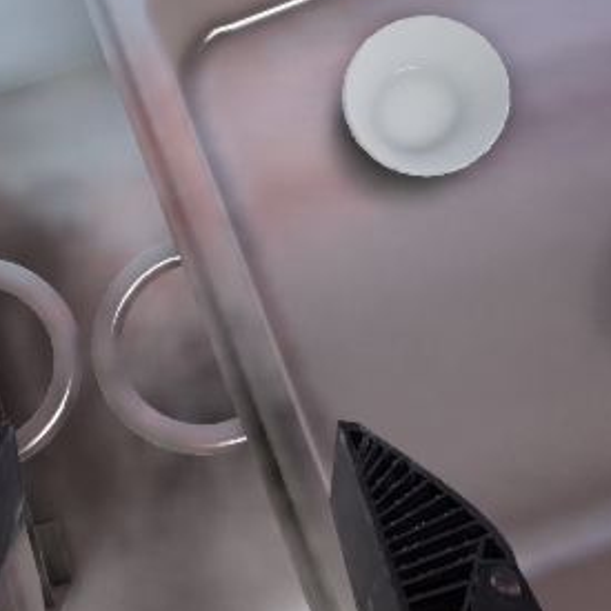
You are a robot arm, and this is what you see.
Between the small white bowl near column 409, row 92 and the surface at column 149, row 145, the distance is 13.6 cm.
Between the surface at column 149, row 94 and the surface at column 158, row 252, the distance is 5.8 cm.
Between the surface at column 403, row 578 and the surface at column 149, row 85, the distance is 18.2 cm.
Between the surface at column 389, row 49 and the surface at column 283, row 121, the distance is 5.6 cm.
